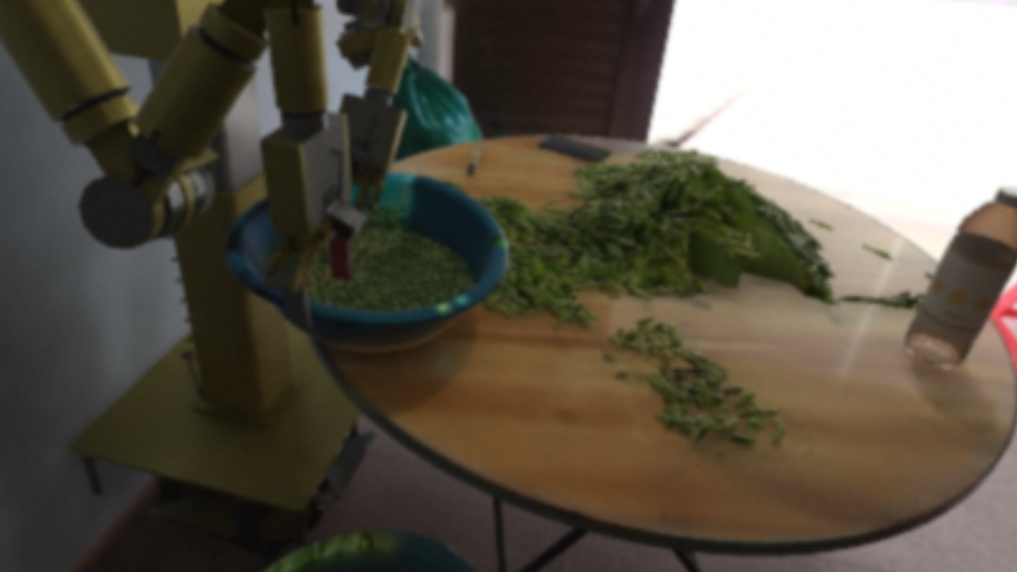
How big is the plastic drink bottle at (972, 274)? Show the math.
Actual span ≈ 27.0 cm
Opposite edges: (928, 362), (1016, 187)
Span in the image = sqrt((1016 - 928)^2 + (362 - 187)^2) = 196 px
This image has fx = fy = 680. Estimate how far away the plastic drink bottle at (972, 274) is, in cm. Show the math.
Depth = focal length * actual span / span in the image = 680 * 27.0 / 196 = 93.7 cm
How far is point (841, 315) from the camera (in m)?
1.104
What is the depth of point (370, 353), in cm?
94.0
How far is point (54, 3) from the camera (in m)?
0.650
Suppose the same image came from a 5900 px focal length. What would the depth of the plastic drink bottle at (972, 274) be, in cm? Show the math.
Depth = focal length * actual span / span in the image = 5900 * 27.0 / 196 = 812.8 cm
